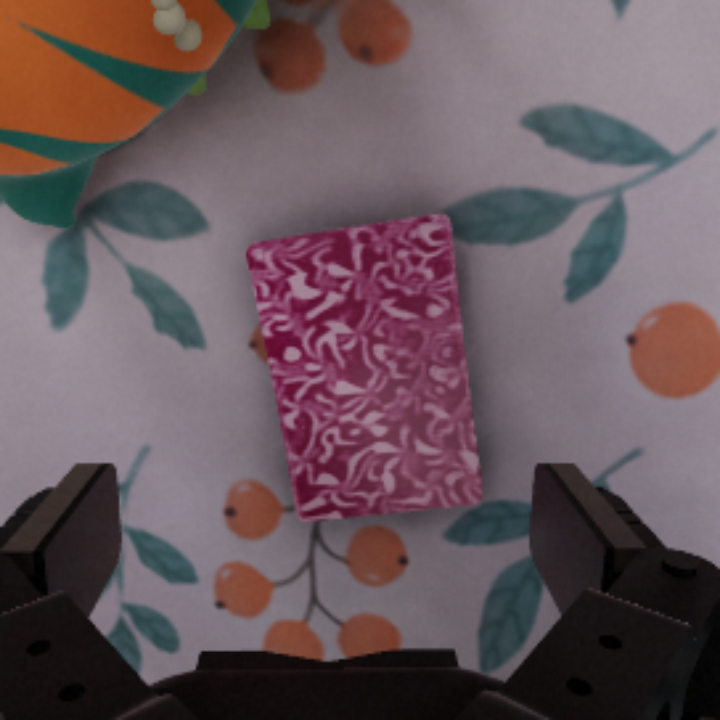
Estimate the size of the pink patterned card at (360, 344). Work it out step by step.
True size ≈ 8.6 cm
Endpoints: (347, 228), (381, 513)
Apparent size = sqrt((381 - 347)^2 + (513 - 228)^2) = 287 px
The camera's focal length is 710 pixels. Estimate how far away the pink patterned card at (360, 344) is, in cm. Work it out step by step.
Distance = focal length * true size / apparent size = 710 * 8.6 / 287 = 21.3 cm
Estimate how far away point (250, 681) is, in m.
0.079
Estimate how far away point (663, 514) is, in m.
0.223
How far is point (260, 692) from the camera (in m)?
0.078
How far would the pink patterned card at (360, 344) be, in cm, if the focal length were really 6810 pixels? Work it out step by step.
Distance = focal length * true size / apparent size = 6810 * 8.6 / 287 = 204.1 cm
